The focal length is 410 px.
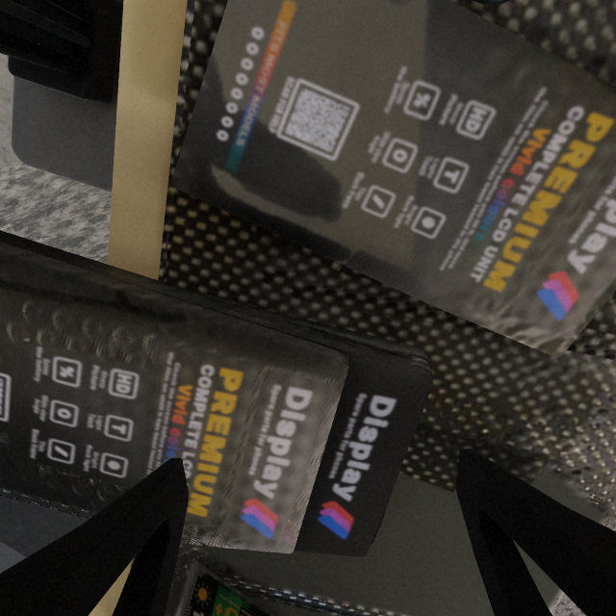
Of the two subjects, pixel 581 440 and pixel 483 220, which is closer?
pixel 483 220

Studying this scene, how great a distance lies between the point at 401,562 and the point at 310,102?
0.255 m

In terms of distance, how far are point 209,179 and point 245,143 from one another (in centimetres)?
2.1

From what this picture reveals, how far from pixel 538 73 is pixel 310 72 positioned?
0.081 metres

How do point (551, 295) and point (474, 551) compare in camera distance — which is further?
point (551, 295)

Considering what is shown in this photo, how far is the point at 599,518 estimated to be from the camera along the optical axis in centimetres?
22.4

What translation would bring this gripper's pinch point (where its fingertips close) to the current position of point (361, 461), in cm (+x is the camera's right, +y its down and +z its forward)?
(1.8, 1.9, 5.7)

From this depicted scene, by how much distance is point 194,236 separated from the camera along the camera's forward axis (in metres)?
0.183

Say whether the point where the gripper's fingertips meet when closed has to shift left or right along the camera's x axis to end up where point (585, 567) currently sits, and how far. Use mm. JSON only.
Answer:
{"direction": "right", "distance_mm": 38}

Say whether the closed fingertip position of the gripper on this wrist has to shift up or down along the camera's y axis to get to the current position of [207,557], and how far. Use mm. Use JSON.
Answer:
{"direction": "down", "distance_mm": 112}

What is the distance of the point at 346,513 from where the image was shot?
177mm

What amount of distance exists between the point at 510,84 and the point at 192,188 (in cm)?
12.5

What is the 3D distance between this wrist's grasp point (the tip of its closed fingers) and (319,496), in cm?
7.4

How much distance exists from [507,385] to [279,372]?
12.2 centimetres

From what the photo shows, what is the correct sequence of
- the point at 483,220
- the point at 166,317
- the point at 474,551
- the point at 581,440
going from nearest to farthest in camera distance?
the point at 474,551 < the point at 166,317 < the point at 483,220 < the point at 581,440

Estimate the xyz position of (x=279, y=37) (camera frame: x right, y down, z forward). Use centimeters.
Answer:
(-1.0, -9.7, 14.5)

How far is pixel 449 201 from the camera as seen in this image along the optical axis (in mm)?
161

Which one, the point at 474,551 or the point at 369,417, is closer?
the point at 474,551

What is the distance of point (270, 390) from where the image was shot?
0.487 ft

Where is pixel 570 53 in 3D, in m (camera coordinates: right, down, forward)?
(0.097, -0.094, 0.150)

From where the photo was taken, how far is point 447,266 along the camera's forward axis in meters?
0.170

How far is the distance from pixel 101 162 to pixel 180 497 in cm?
80.4

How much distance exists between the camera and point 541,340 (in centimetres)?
17.9

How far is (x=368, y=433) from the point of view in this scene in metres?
0.162

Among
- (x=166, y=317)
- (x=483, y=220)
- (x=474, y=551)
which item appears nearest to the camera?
(x=474, y=551)

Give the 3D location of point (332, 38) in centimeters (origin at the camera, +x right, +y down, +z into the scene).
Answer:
(0.9, -9.5, 14.4)

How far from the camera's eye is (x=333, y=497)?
17.5cm
